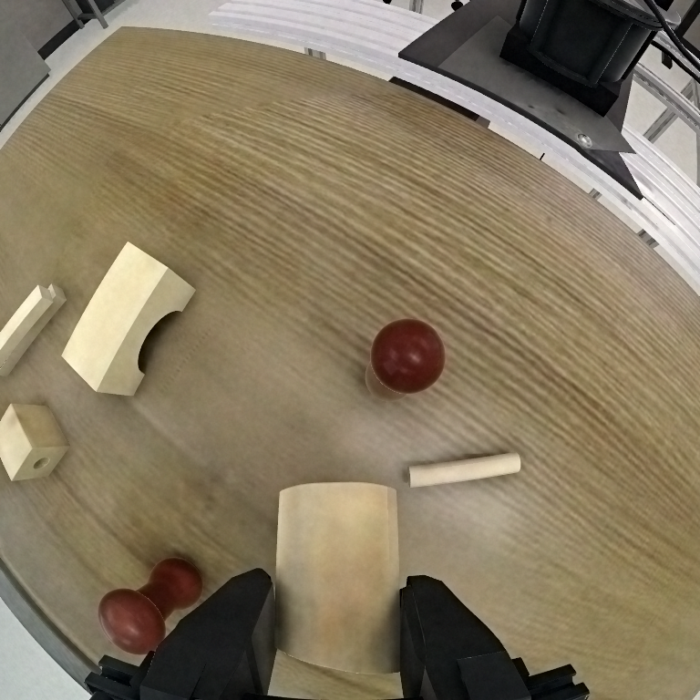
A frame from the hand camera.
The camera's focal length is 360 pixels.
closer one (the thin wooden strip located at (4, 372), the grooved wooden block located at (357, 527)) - the grooved wooden block
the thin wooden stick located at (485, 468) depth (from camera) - 134 millimeters
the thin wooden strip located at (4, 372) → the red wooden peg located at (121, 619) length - 170 millimeters
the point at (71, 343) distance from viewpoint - 128 millimeters
